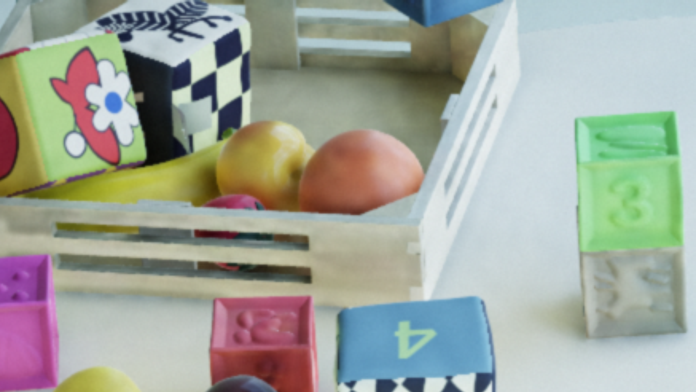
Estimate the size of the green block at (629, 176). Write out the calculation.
Real size ~ 7.5 cm
Edges: (627, 113), (632, 248)
Size in the image = sqrt((632 - 627)**2 + (248 - 113)**2) = 135 px
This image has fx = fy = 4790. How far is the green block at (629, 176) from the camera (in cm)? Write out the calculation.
Distance from the camera = focal length * real size / size in the image = 4790 * 7.5 / 135 = 266.1 cm
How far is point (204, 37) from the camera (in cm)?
276.3
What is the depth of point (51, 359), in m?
2.592
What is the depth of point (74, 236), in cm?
267.4
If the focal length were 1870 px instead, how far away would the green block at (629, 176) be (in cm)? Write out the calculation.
Distance from the camera = focal length * real size / size in the image = 1870 * 7.5 / 135 = 103.9 cm
